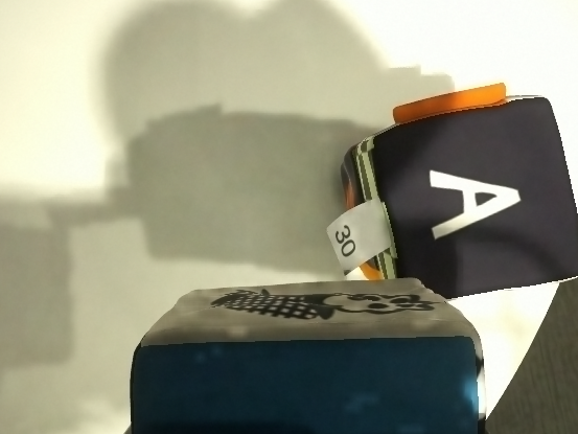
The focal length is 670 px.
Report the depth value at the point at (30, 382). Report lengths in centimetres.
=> That's 43.1 cm.
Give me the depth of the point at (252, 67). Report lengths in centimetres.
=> 42.3 cm from the camera.
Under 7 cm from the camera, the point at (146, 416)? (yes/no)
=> no
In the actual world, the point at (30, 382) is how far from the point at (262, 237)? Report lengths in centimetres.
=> Estimated: 17.4 cm.
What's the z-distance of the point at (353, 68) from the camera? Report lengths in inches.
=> Depth: 16.6 in.
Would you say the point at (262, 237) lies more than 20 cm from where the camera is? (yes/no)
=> yes
